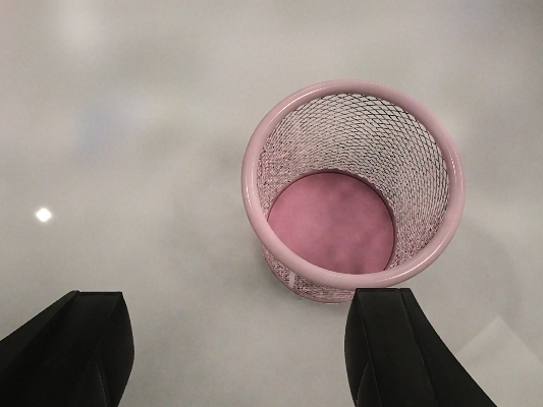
Q: Estimate the camera's range to the pink pen holder seen at (332, 242).
Options: 9.3 cm | 16.1 cm | 27.7 cm
A: 27.7 cm
Q: What's the range from the camera to the point at (124, 337)?
Options: 10.6 cm | 6.0 cm | 1.9 cm | 3.4 cm
A: 10.6 cm
Q: What is the distance between the point at (358, 315) and the pink pen holder seen at (332, 242), measured point to point?
Options: 31.0 cm | 17.4 cm
A: 17.4 cm
Q: Estimate the real-world distance between the point at (124, 337) and the point at (7, 357).
Options: 2.6 cm | 22.3 cm | 5.3 cm | 10.9 cm
A: 2.6 cm
Q: Can you tell how far the point at (449, 379) is from the camera?
Options: 15.5 cm | 8.4 cm
A: 8.4 cm
Q: Which one's further back, the point at (452, 168) or the point at (358, 315)?
Options: the point at (452, 168) | the point at (358, 315)
A: the point at (452, 168)
Q: Distance, the point at (452, 168) to the point at (400, 335)?
Options: 18.2 cm | 11.1 cm | 4.2 cm | 6.8 cm
A: 11.1 cm
